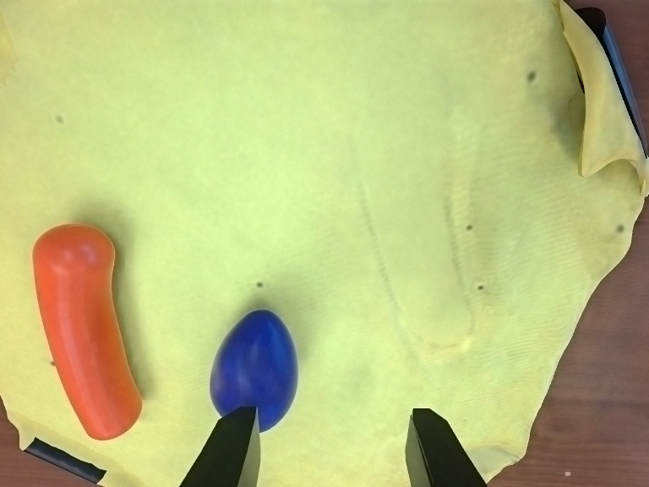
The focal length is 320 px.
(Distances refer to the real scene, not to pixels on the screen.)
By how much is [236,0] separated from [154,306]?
0.416ft

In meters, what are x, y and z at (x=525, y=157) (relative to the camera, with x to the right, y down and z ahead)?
(0.074, -0.031, 0.117)

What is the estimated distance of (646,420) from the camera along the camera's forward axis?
188 millimetres

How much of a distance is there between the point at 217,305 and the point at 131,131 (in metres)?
0.079

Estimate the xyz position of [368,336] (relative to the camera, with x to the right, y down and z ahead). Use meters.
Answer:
(0.022, 0.046, 0.156)

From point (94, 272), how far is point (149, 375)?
78mm

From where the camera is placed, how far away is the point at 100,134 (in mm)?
115

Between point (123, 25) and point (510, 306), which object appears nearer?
point (123, 25)

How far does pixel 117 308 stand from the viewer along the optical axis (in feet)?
0.490

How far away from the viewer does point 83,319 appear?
0.126 metres

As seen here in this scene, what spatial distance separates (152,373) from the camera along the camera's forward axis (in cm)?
16.8

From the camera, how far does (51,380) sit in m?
0.171

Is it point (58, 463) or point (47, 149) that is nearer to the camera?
point (47, 149)

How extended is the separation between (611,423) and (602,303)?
0.311 feet

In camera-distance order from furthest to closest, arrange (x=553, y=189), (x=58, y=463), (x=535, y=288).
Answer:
(x=58, y=463)
(x=535, y=288)
(x=553, y=189)

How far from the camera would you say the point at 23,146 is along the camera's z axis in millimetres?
117

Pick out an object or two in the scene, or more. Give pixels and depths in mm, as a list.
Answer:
- blue egg (251, 372): 120 mm

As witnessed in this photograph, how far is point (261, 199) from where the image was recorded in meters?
0.126
